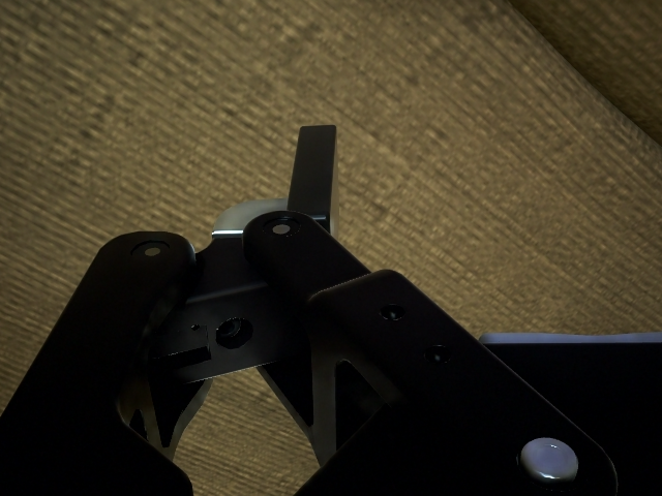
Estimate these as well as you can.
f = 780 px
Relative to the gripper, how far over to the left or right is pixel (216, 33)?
left: 71 millimeters

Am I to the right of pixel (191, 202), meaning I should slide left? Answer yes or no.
yes

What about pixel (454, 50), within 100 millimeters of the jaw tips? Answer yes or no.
yes

